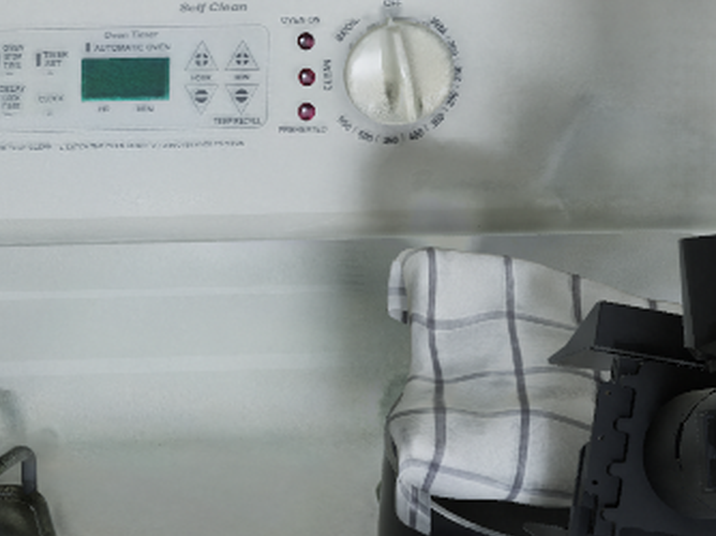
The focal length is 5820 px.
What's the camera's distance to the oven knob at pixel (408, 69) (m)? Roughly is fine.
2.9 m

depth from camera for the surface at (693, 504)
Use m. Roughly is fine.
2.5 m

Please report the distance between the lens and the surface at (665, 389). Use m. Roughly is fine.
2.6 m

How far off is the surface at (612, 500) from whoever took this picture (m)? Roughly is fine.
2.6 m

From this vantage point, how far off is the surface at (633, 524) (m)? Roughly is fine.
2.6 m

